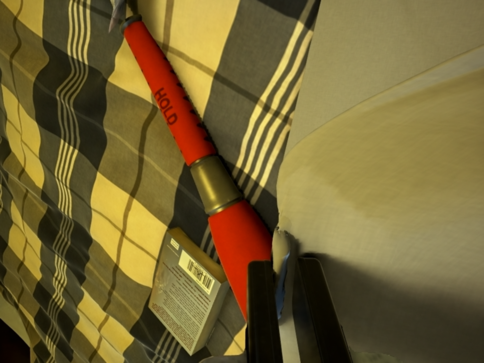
Operator: Does the small rectangular box near (204, 289) appear on the left or right relative to the tool tip?
Robot: left
Operator: How far is the red bat near (233, 232) from the end of the gripper fingers? [inches]
Robot: 8.9
Operator: how far do I still have to push forward to be even with the small rectangular box near (204, 289)
[inches]
Robot: 9.0
